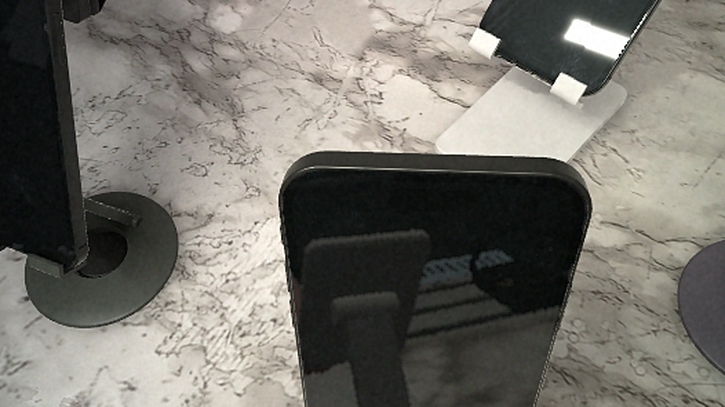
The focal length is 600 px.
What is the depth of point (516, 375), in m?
0.171
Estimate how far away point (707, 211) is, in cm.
32.8
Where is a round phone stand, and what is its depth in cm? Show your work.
Position in the image: (108, 280)
Edge pixels: (50, 319), (159, 205)
Size in pixels = sqrt((159 - 50)^2 + (319 - 205)^2) = 158 px
True size ≈ 8.4 cm
Depth = focal length * true size / size in pixels = 600 * 8.4 / 158 = 31.9 cm
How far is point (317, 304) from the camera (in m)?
0.161
